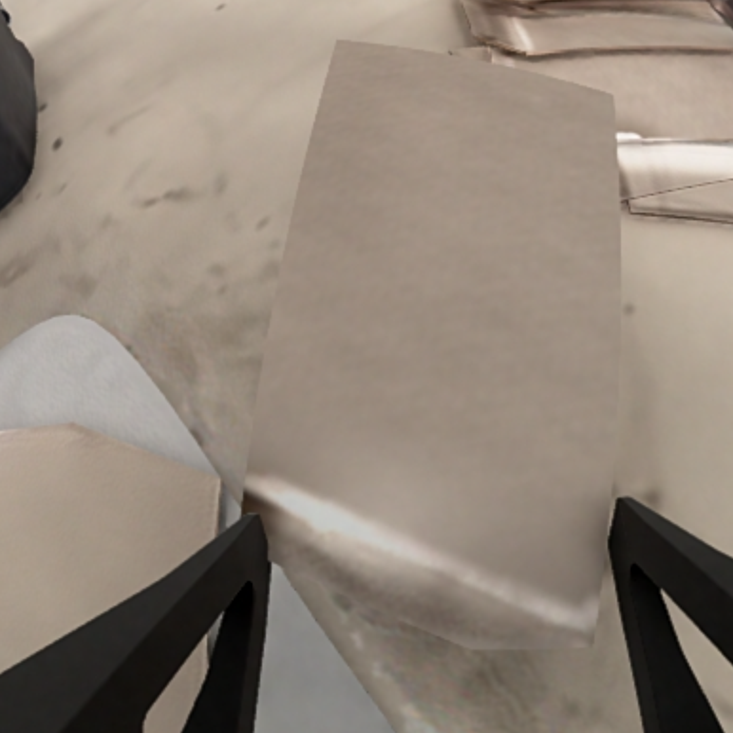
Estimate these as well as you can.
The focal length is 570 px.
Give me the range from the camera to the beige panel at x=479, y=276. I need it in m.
About 0.143 meters.
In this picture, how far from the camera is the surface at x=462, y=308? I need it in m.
About 0.139 meters.
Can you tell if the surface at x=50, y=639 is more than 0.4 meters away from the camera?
No.
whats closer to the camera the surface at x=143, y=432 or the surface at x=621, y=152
The surface at x=143, y=432.
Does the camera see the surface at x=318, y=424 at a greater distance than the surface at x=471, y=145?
No.
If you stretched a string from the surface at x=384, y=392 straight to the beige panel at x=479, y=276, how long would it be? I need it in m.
About 0.040 meters.
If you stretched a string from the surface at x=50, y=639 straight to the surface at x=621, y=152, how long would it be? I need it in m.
About 0.337 meters.
